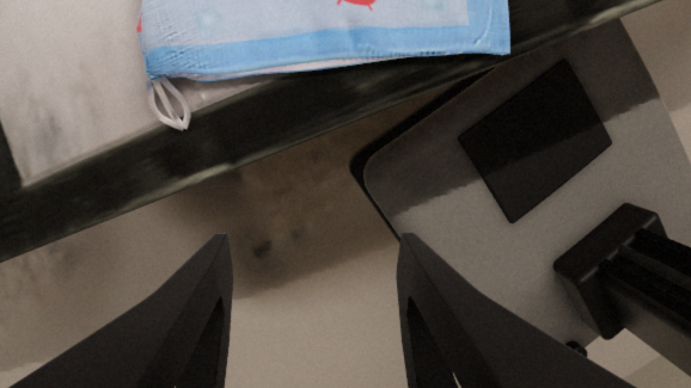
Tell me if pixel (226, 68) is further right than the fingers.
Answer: nope
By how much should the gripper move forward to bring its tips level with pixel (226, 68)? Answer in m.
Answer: Roughly 0.224 m ahead of the tips.
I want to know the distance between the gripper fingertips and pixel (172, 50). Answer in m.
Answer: 0.246 m.
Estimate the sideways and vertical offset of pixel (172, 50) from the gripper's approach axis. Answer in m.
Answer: It's 0.092 m left and 0.032 m down.
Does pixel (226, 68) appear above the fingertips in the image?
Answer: Yep.
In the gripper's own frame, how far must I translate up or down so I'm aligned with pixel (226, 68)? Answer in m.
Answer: Move 0.045 m down.
